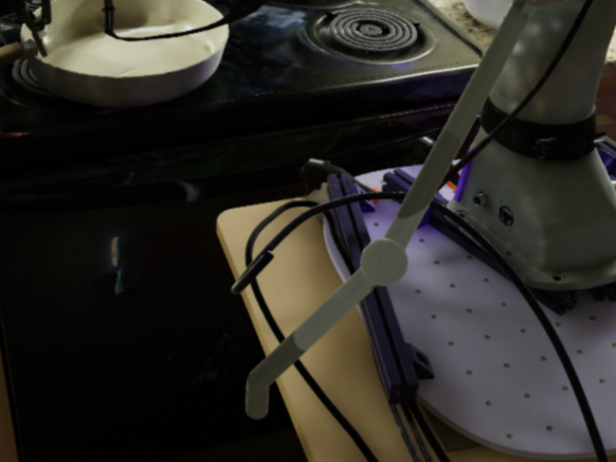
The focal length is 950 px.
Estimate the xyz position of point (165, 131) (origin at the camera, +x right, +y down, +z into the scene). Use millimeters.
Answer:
(-187, -130, 1236)

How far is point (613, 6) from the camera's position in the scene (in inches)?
38.36

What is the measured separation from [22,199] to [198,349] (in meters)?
0.42

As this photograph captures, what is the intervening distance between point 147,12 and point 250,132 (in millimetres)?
266

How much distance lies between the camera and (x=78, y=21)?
4.544 ft

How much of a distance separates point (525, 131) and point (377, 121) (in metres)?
0.38

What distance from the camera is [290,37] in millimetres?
1439

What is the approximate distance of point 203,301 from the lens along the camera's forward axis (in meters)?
1.44

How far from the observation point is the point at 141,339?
1.43 metres

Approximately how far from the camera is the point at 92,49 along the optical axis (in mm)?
1348

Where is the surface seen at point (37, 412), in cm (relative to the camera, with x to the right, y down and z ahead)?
(-41.0, 27.4, 143.8)

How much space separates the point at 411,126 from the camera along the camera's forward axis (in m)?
1.40

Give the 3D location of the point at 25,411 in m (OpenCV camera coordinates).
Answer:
(-0.425, 0.271, 1.427)

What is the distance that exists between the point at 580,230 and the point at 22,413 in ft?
2.85

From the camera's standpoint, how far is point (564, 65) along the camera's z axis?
0.97m

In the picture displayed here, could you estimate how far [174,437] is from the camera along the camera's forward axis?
1591 mm
